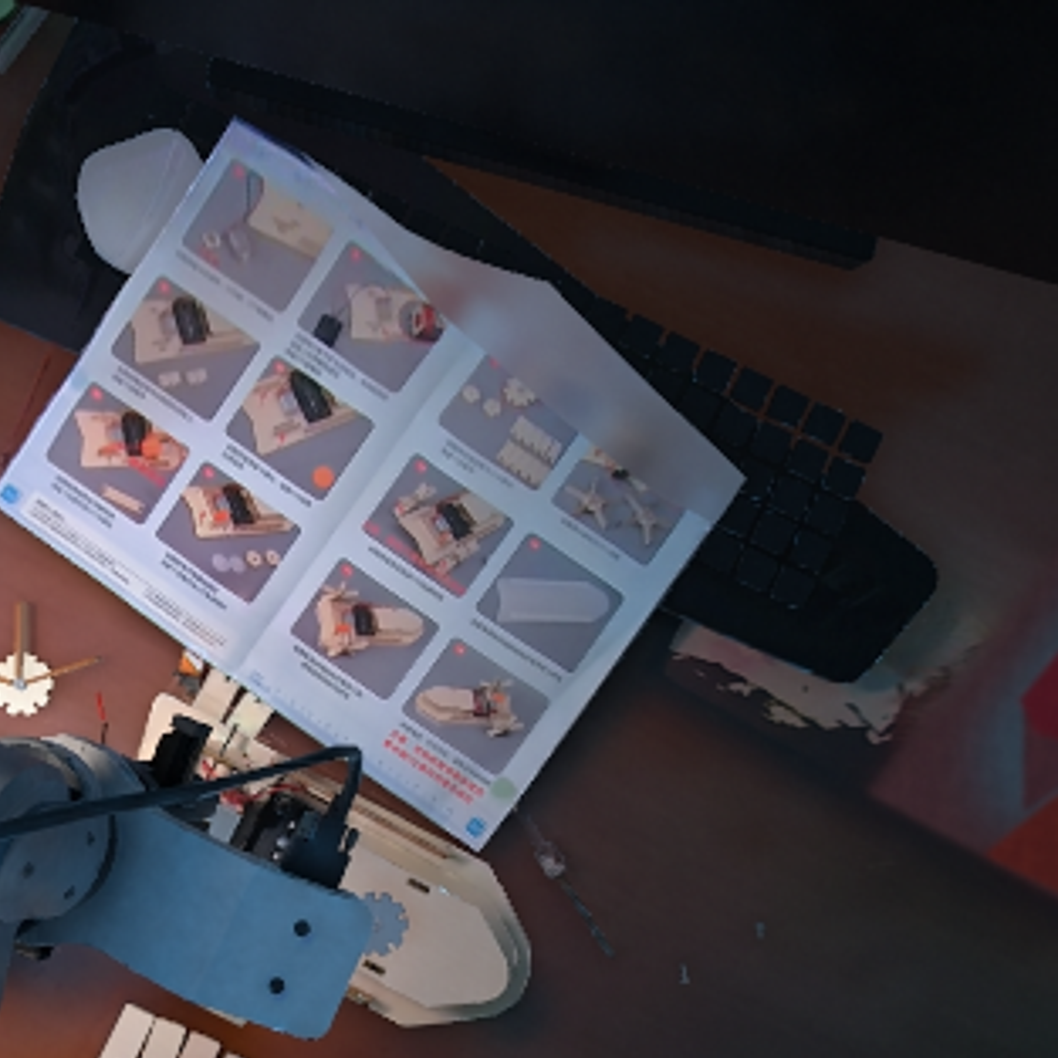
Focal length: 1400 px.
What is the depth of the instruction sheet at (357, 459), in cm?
63.8
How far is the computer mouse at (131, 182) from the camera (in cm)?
63.0
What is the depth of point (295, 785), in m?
0.65
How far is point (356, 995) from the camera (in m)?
0.64
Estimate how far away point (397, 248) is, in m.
0.62
